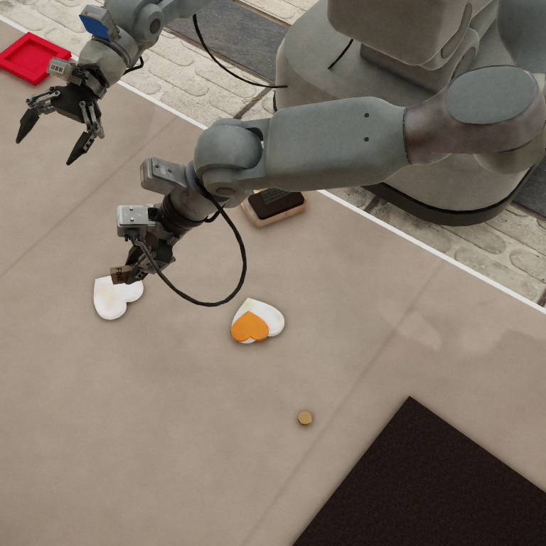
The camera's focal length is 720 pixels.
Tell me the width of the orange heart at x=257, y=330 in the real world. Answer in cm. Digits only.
5.1
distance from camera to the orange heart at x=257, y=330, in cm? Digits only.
115.2
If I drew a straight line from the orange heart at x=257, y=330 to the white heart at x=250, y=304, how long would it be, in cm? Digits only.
5.4
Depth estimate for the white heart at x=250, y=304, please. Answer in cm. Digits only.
118.5
